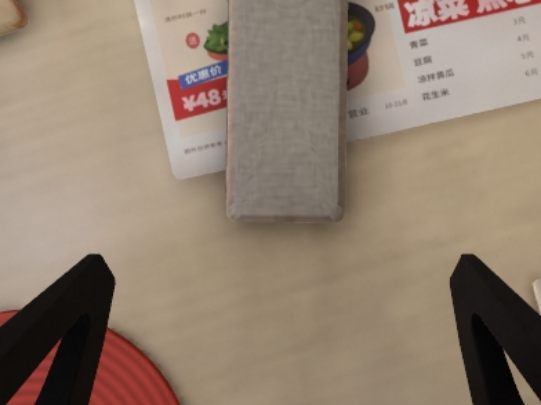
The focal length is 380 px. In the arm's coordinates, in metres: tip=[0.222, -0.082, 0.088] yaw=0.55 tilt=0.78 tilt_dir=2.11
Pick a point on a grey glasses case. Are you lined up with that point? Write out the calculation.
Grey glasses case: at (309, 68)
Spot straight below the gripper: (288, 228)
Offset right in the picture ≈ 0.011 m
Offset up in the picture ≈ 0.080 m
Picture right, in the arm's axes = (cos(yaw), sin(yaw)) = (cos(0.55), sin(0.55)) = (0.853, 0.523)
Picture up, in the arm's axes = (-sin(yaw), cos(yaw)) = (-0.523, 0.853)
Move = offset right * picture right + offset up * picture up = 0.011 * (0.853, 0.523) + 0.080 * (-0.523, 0.853) = (-0.032, 0.074) m
Goal = tip + move = (0.222, -0.082) + (-0.032, 0.074) = (0.190, -0.008) m
Distance to move = sqrt((-0.032)^2 + 0.074^2) = 0.081 m
Lined up (within 0.02 m)? 0.081 >= 0.02, so no
